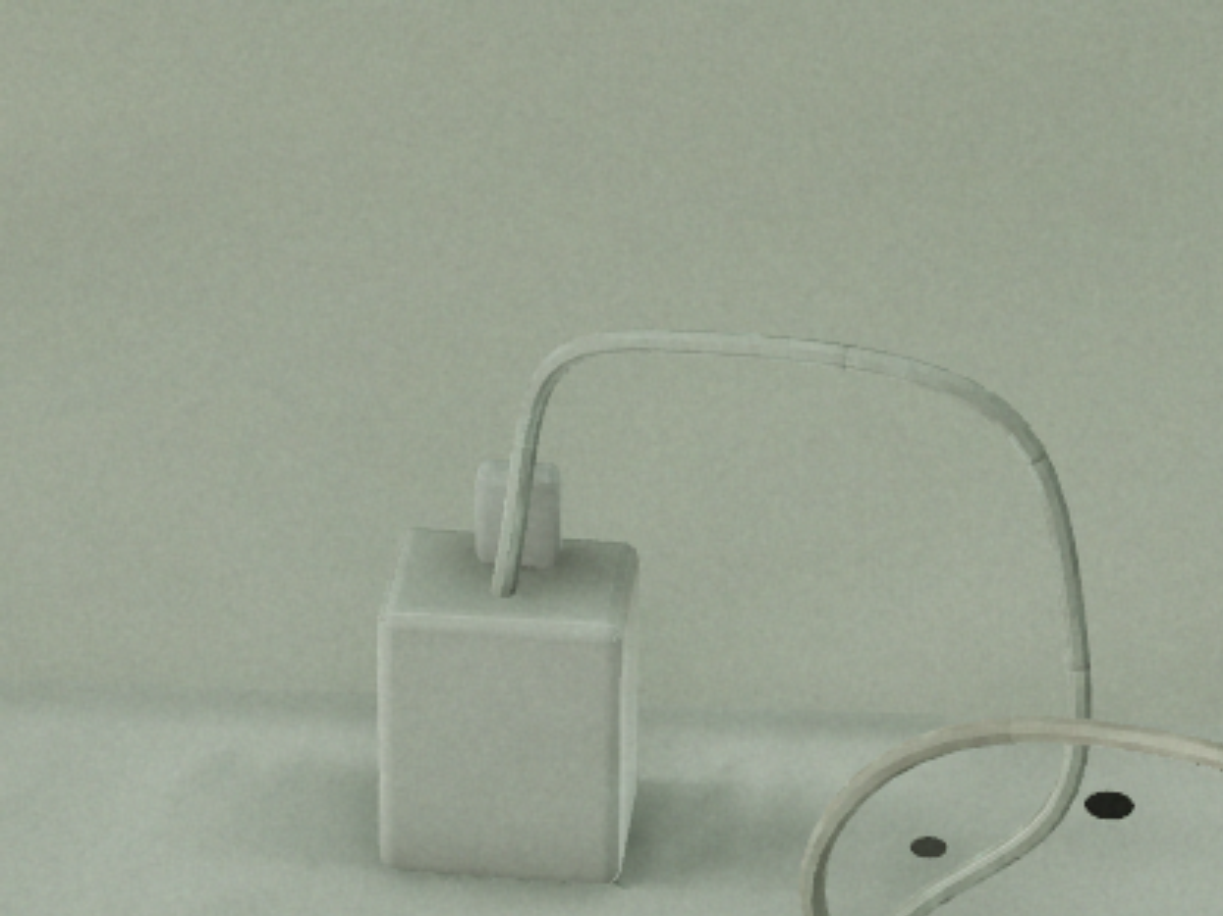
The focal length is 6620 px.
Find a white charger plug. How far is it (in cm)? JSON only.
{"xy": [487, 776], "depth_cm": 110.1}
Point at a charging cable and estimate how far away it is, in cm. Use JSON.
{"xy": [523, 502], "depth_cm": 108.3}
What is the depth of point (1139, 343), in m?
1.270
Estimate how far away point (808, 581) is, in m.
1.195
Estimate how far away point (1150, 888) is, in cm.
111.7
